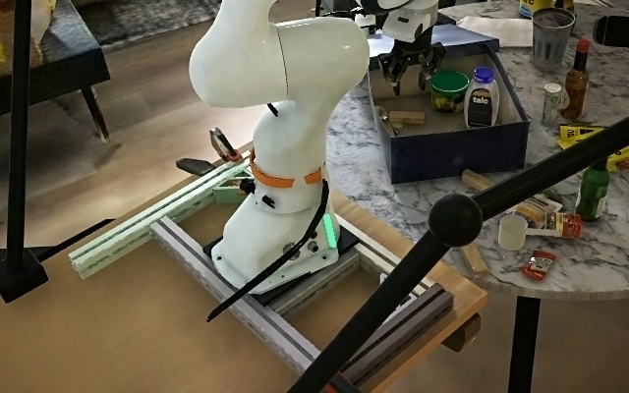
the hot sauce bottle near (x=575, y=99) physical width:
5 cm
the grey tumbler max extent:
14 cm
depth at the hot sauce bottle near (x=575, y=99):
159 cm
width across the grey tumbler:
8 cm
